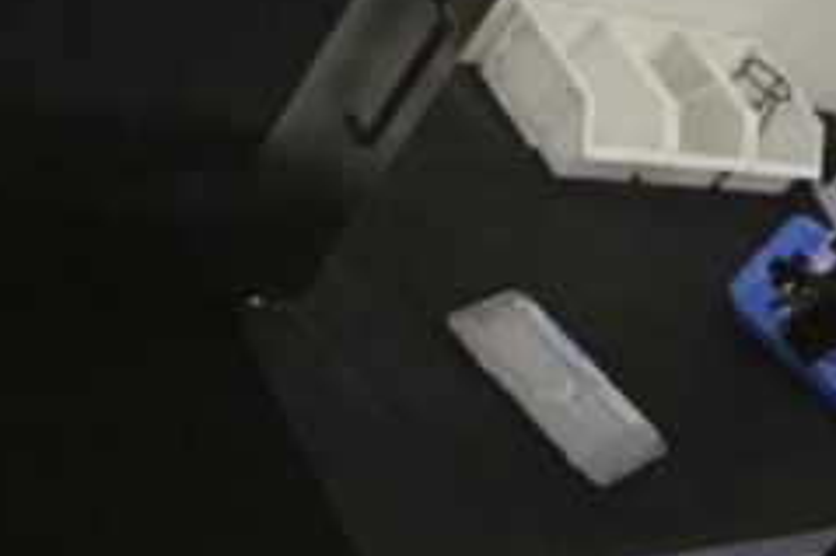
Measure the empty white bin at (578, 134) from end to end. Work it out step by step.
Real span: about 25.4 cm
Endpoints: (517, 14), (636, 172)
Apparent span = sqrt((636 - 517)^2 + (172 - 14)^2) = 198 px
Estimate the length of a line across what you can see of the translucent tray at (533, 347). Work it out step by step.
Real span: about 24.5 cm
Endpoints: (481, 304), (633, 467)
Apparent span = sqrt((633 - 481)^2 + (467 - 304)^2) = 223 px
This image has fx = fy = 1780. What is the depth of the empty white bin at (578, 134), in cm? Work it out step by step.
Depth = focal length * real span / apparent span = 1780 * 25.4 / 198 = 228.3 cm
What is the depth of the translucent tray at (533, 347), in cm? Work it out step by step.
Depth = focal length * real span / apparent span = 1780 * 24.5 / 223 = 195.6 cm
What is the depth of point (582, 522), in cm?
177.1
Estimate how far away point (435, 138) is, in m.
2.141
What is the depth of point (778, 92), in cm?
258.7
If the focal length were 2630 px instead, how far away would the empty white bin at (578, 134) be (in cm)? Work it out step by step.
Depth = focal length * real span / apparent span = 2630 * 25.4 / 198 = 337.4 cm
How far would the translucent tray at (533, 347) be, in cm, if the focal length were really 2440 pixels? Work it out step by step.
Depth = focal length * real span / apparent span = 2440 * 24.5 / 223 = 268.1 cm
